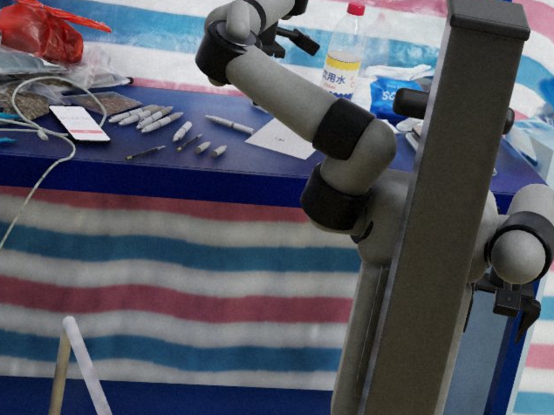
Measured from the camera, the farther of the spot at [427, 412] and the frosted bag at [23, 63] is the frosted bag at [23, 63].
Measured from the camera, the farther of the spot at [418, 406] and the clear water bottle at [341, 66] is the clear water bottle at [341, 66].
Measured from the camera, the farther of the spot at [172, 183] and the spot at [130, 345] is the spot at [130, 345].
Seen from the camera, the phone at [71, 122] lies at a depth of 3.33 meters.
For the spot at [4, 83] versus the spot at [415, 370], the deeper object is the spot at [4, 83].
The z-distance from the camera to the red plastic bag at [18, 33] is 3.43 meters.
The estimated depth of the spot at [21, 409] from the camera is 3.67 meters.
